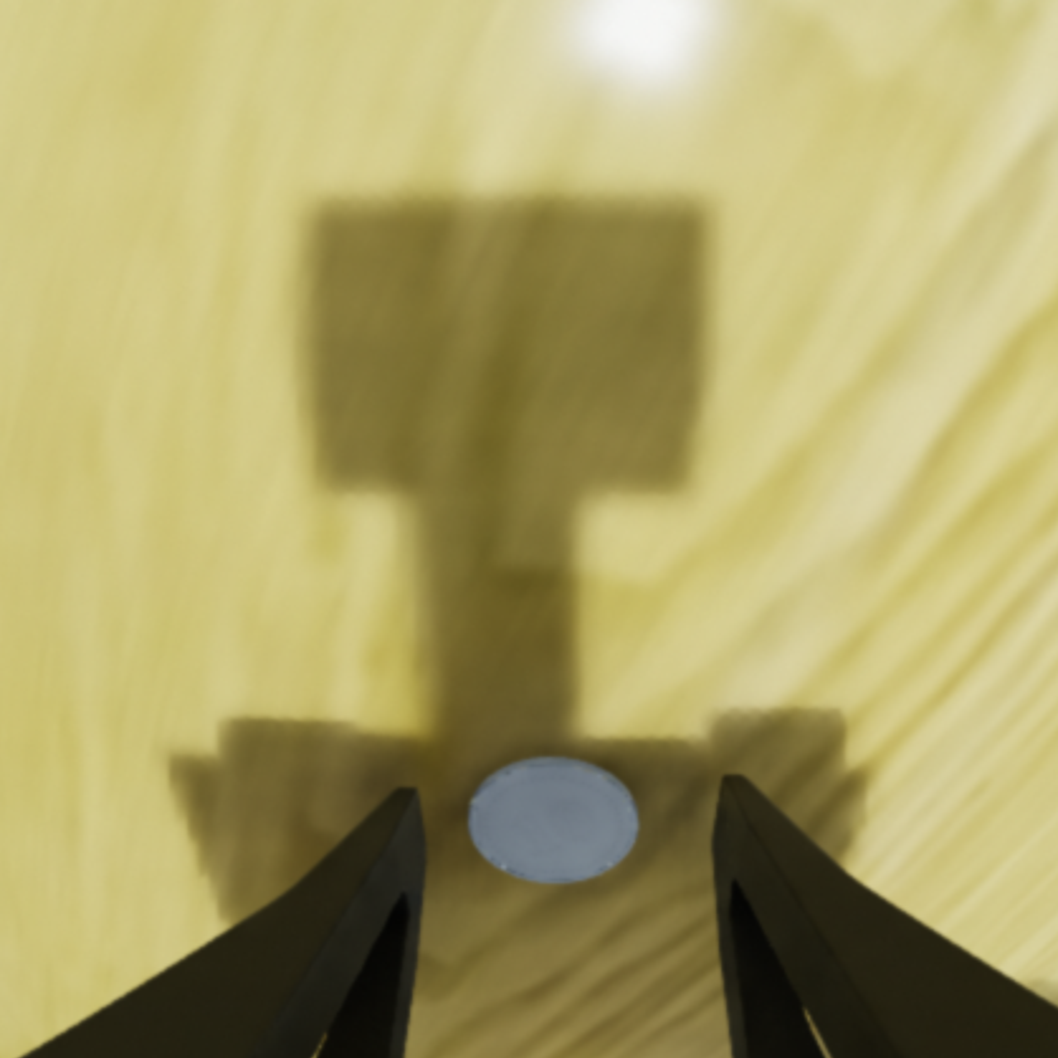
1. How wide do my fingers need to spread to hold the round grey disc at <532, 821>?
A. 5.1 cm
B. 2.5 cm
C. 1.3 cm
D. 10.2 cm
B.
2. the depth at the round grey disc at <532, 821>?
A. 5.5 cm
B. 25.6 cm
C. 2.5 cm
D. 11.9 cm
D.
